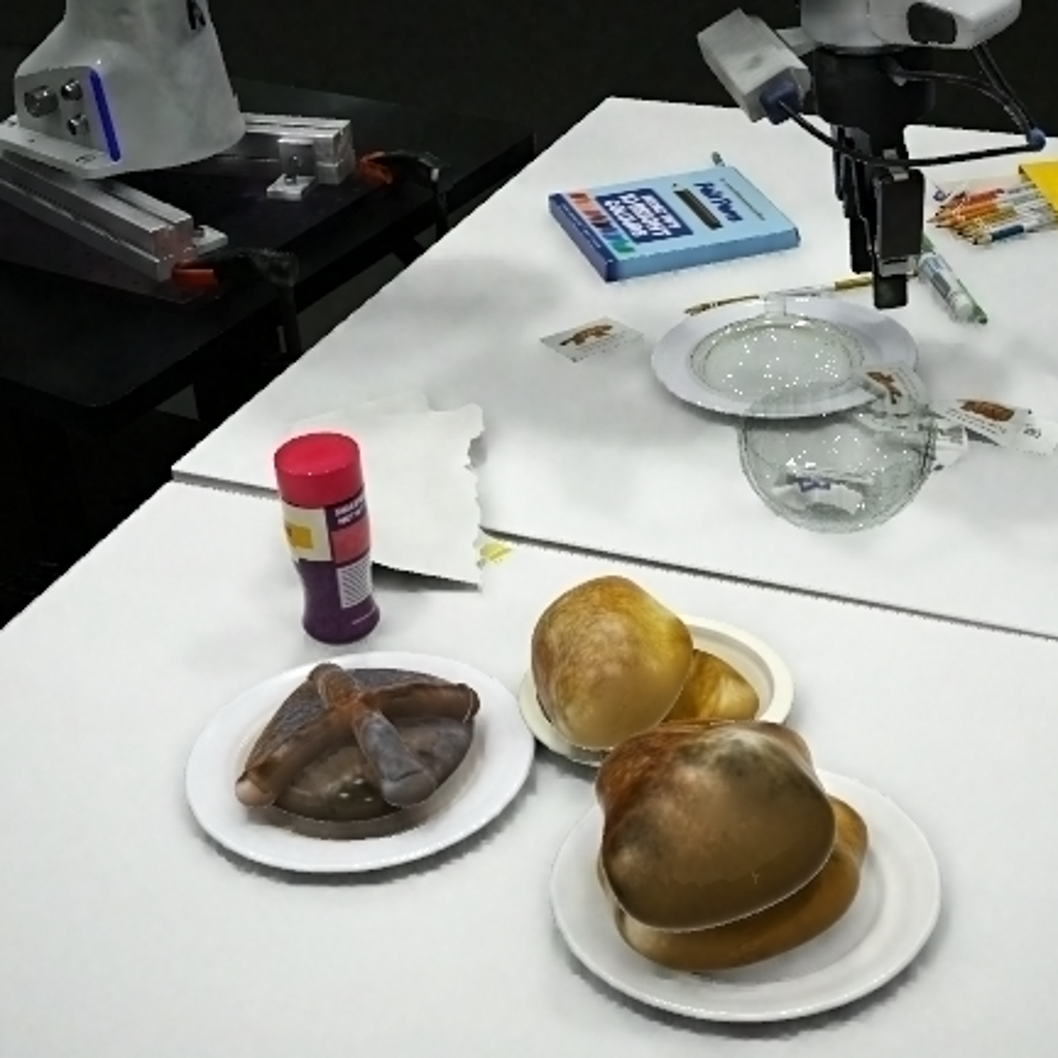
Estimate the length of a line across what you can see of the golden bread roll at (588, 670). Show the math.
Actual size ≈ 8.9 cm
Edge pixels: (539, 699), (680, 618)
Size in the image = sqrt((680 - 539)^2 + (699 - 618)^2) = 163 px
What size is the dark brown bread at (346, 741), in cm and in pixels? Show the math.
Actual size ≈ 11.0 cm
Edge pixels: (266, 726), (460, 764)
Size in the image = sqrt((460 - 266)^2 + (764 - 726)^2) = 198 px
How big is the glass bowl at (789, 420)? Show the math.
Actual size ≈ 12.0 cm
Edge pixels: (740, 456), (935, 456)
Size in the image = 935 - 740 = 195 px
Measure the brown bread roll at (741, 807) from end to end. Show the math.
Actual size ≈ 10.7 cm
Edge pixels: (600, 854), (820, 781)
Size in the image = sqrt((820 - 600)^2 + (854 - 781)^2) = 232 px
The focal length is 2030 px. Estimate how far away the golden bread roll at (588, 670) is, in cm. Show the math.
Distance from the camera = focal length * actual size / size in the image = 2030 * 8.9 / 163 = 110.8 cm
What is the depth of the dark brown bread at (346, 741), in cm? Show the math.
Distance from the camera = focal length * actual size / size in the image = 2030 * 11.0 / 198 = 112.8 cm
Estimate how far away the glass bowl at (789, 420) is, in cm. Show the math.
Distance from the camera = focal length * actual size / size in the image = 2030 * 12.0 / 195 = 124.9 cm
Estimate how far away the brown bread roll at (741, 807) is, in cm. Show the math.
Distance from the camera = focal length * actual size / size in the image = 2030 * 10.7 / 232 = 93.6 cm
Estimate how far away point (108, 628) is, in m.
1.25
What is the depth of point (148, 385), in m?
1.52
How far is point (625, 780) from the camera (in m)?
0.95
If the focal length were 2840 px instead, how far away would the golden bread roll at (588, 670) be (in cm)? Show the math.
Distance from the camera = focal length * actual size / size in the image = 2840 * 8.9 / 163 = 155.1 cm
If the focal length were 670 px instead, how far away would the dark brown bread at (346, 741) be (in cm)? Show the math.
Distance from the camera = focal length * actual size / size in the image = 670 * 11.0 / 198 = 37.2 cm
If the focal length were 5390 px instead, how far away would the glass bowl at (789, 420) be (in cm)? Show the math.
Distance from the camera = focal length * actual size / size in the image = 5390 * 12.0 / 195 = 331.7 cm
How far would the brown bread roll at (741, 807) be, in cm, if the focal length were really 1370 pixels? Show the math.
Distance from the camera = focal length * actual size / size in the image = 1370 * 10.7 / 232 = 63.2 cm
